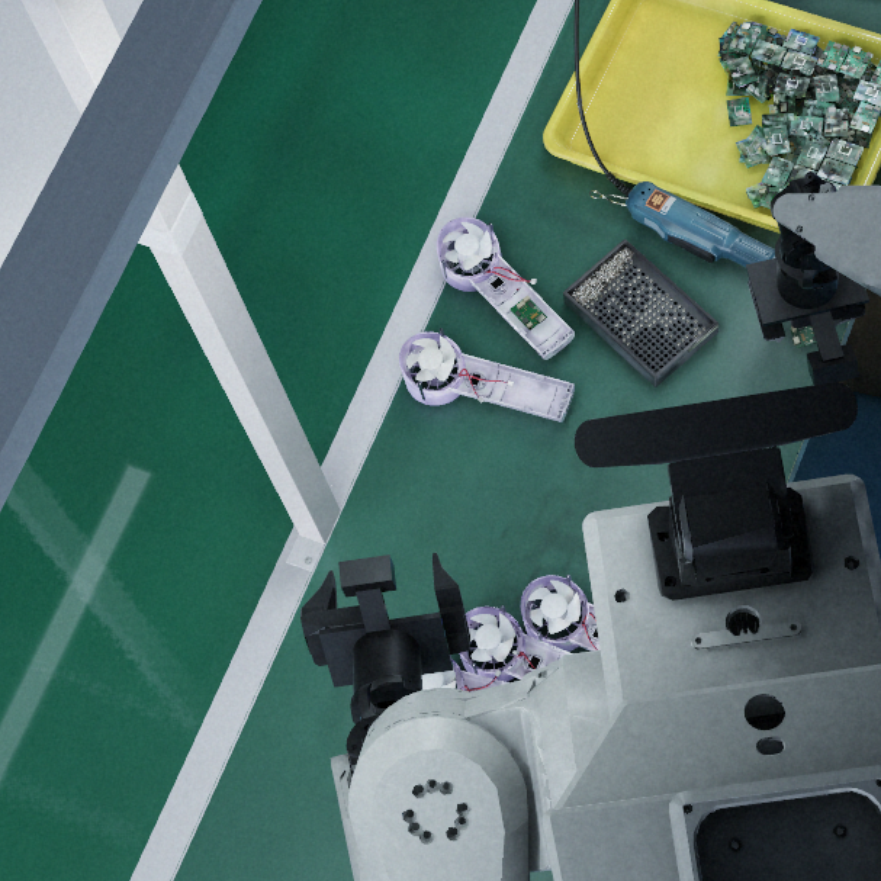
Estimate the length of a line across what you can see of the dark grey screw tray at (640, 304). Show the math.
True size ≈ 9.0 cm
Opposite edges: (610, 345), (670, 280)
Apparent size = sqrt((670 - 610)^2 + (345 - 280)^2) = 88 px
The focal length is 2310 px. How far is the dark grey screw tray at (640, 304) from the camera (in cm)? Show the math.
Depth = focal length * true size / apparent size = 2310 * 9.0 / 88 = 236.2 cm
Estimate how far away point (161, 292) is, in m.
2.445
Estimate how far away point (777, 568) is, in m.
1.448
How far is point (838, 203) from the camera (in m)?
2.028
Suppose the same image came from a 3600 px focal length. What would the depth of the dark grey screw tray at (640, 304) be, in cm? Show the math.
Depth = focal length * true size / apparent size = 3600 * 9.0 / 88 = 368.2 cm
